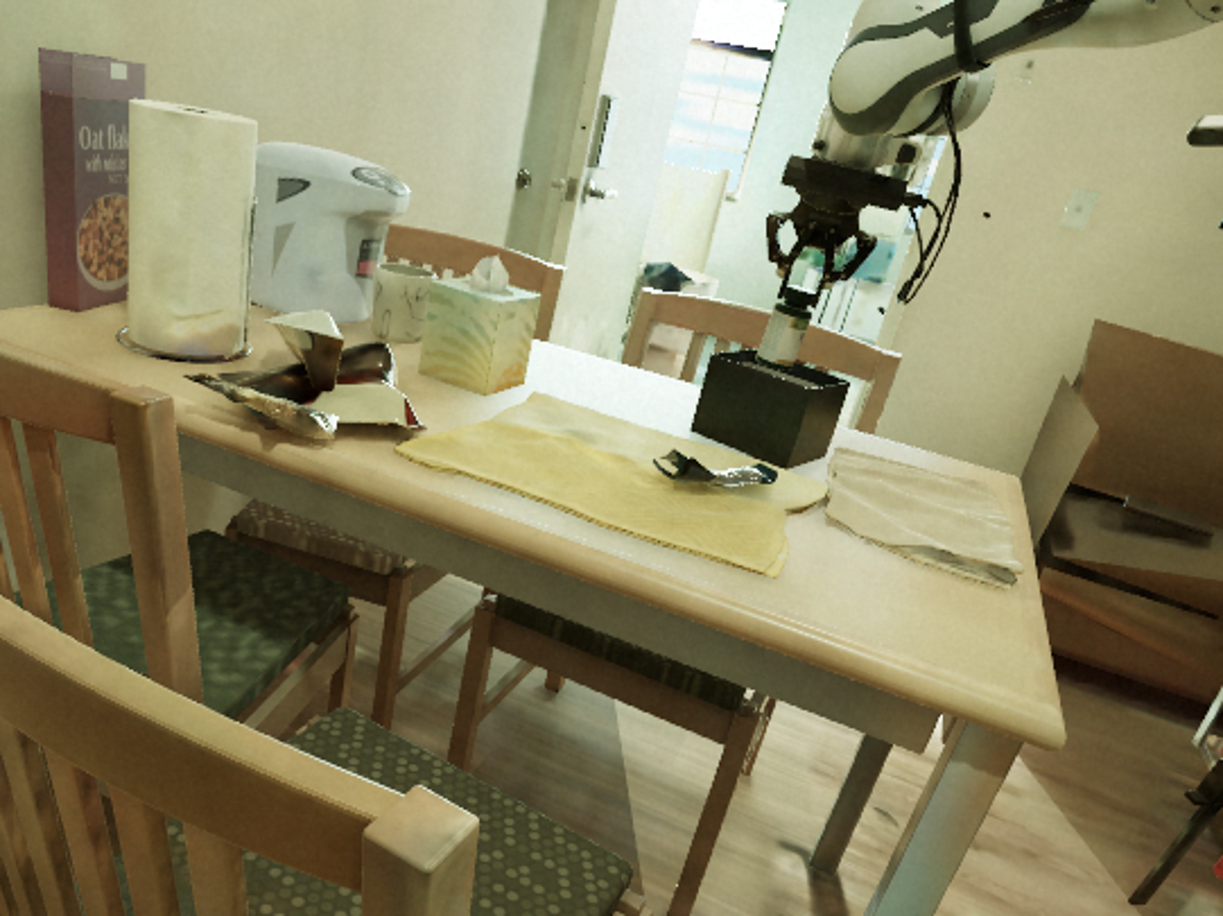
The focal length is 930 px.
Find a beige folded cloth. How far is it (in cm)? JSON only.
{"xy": [923, 530], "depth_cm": 106.2}
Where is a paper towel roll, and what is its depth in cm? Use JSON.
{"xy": [184, 290], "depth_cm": 114.4}
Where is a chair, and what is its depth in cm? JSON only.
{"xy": [209, 652], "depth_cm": 118.6}
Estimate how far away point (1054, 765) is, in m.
2.14
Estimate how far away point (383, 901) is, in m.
0.38
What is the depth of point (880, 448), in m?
1.39
